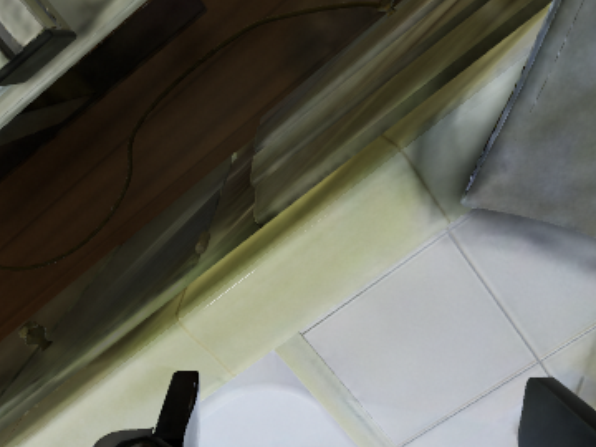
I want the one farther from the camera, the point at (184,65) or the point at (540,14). The point at (184,65)
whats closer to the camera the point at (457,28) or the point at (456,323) The point at (456,323)
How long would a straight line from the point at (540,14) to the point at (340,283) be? 0.184 m
